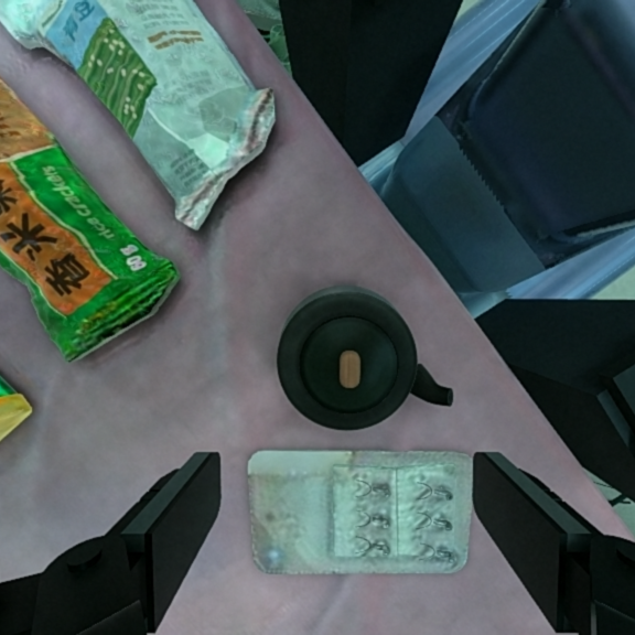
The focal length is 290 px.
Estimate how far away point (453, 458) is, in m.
0.235
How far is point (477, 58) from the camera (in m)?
0.550
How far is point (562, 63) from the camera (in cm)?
22.7
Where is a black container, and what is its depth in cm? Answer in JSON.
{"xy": [309, 319], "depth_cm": 17.7}
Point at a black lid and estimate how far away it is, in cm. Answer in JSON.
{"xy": [350, 352], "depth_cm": 16.3}
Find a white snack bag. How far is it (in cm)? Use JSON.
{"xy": [196, 153], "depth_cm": 20.0}
